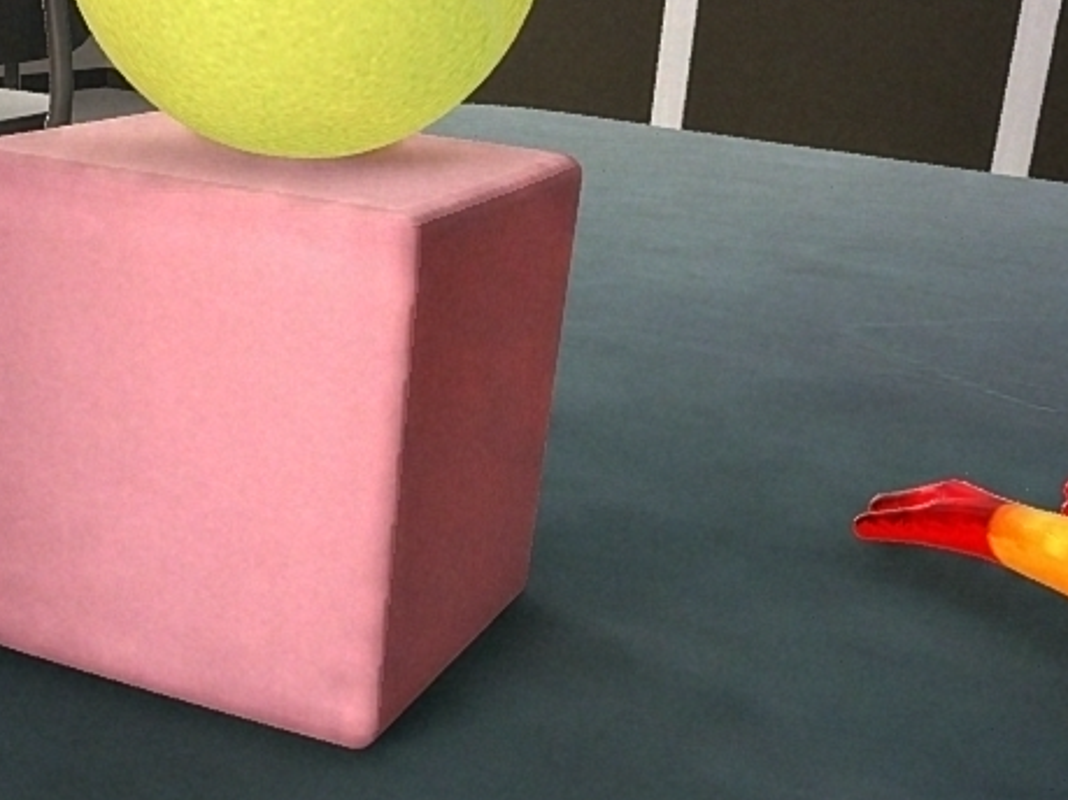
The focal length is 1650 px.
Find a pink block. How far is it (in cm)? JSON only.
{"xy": [122, 501], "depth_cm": 21.7}
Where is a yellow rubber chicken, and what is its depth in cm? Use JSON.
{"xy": [948, 512], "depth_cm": 27.2}
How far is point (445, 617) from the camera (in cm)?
22.8
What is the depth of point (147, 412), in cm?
21.2
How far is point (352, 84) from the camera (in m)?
0.208
